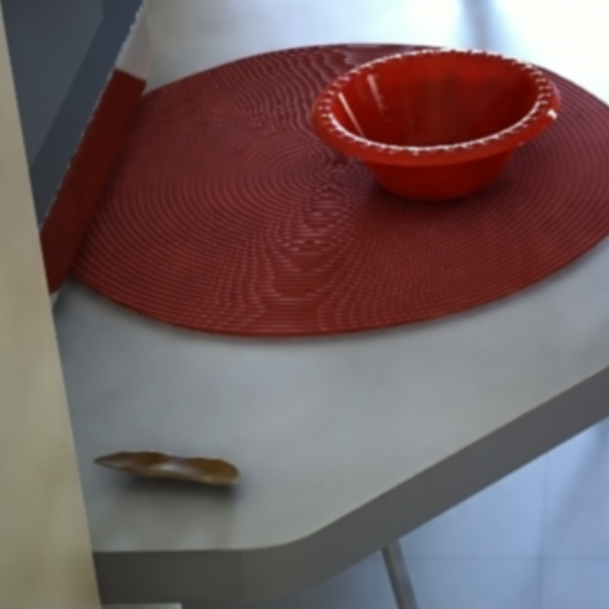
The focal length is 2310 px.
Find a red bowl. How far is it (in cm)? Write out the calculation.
Pixel: (415, 96)
Edge pixels: (311, 125), (548, 125)
Apparent span = 548 - 311 = 237 px
Real span ≈ 14.1 cm
Depth = focal length × real span / apparent span = 2310 × 14.1 / 237 = 137.4 cm
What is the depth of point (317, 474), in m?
1.145
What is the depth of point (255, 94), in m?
1.529
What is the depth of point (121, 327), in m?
1.285
